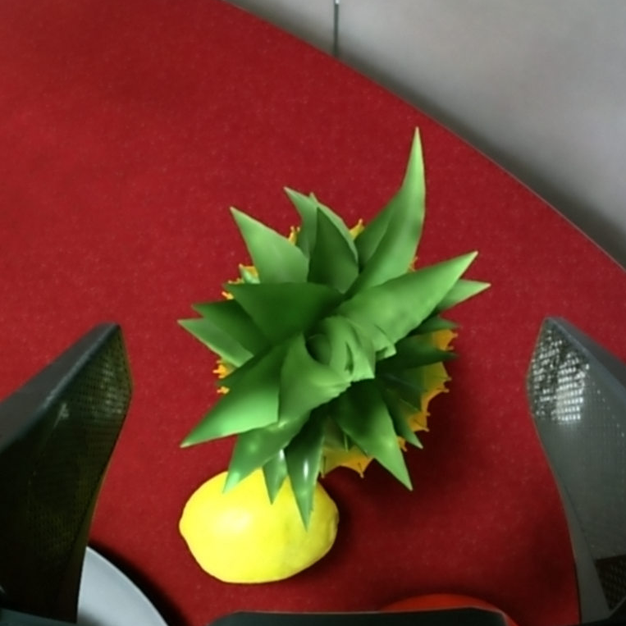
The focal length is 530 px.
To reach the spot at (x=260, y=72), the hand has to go left.
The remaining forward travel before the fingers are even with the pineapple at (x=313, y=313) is 0.9 cm.
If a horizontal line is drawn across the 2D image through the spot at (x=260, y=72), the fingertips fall below it.
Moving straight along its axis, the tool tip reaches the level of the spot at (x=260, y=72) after 25.4 cm.
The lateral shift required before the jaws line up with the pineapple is 0.5 cm left.
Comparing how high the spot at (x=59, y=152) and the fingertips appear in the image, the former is higher.
